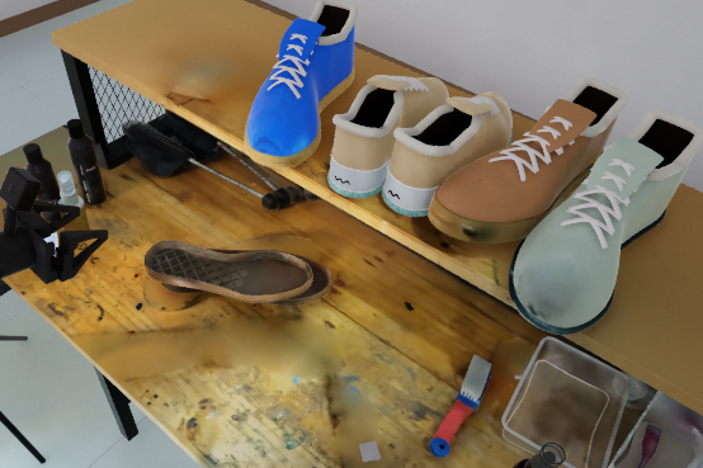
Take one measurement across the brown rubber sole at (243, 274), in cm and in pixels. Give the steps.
Real size ≈ 25.9 cm
Endpoints: (144, 264), (312, 281)
Size in the image = √((312 − 144)² + (281 − 264)²) = 169 px
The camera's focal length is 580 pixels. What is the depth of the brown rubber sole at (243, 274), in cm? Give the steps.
Depth = focal length × real size / size in the image = 580 × 25.9 / 169 = 88.9 cm
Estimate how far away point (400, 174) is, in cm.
62.5
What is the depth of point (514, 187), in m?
0.586
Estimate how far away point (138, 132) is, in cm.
111.6
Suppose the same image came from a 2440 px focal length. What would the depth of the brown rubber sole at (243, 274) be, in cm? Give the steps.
Depth = focal length × real size / size in the image = 2440 × 25.9 / 169 = 373.9 cm
